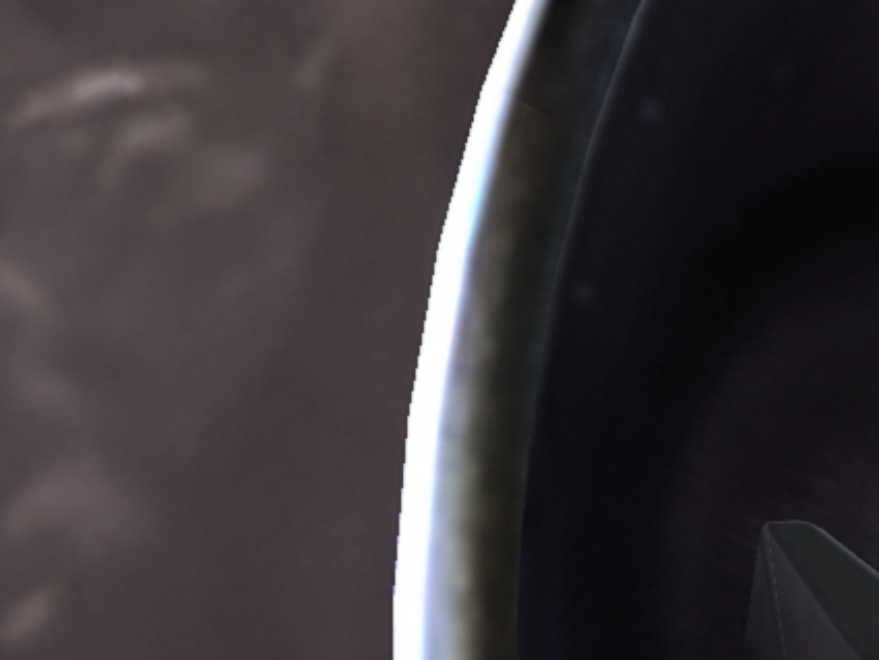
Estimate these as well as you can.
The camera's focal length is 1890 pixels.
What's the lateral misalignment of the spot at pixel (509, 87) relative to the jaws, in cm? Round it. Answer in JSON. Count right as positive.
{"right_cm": 1}
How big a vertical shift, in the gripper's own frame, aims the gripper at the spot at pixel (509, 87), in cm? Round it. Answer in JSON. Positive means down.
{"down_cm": -3}
